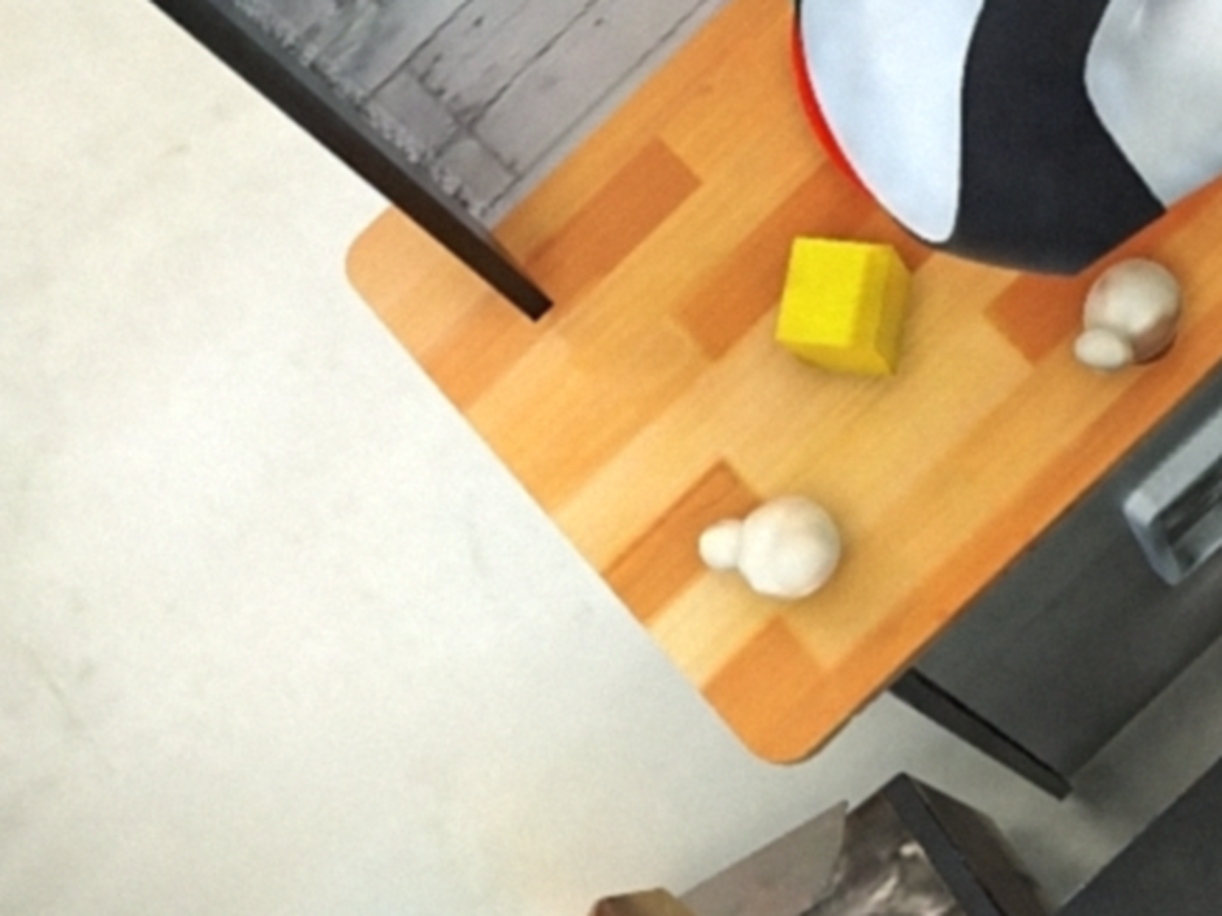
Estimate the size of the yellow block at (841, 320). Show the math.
Physical span ≈ 5.1 cm
Endpoints: (833, 370), (856, 241)
Span in pixels = √((856 − 833)² + (370 − 241)²) = 131 px
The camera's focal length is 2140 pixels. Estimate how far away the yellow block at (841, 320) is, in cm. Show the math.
Depth = focal length × physical span ÷ span in pixels = 2140 × 5.1 ÷ 131 = 83.3 cm
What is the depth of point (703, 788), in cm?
135.1
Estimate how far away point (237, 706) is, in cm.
146.1
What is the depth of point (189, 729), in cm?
146.7
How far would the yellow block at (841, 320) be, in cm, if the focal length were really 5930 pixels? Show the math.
Depth = focal length × physical span ÷ span in pixels = 5930 × 5.1 ÷ 131 = 230.9 cm
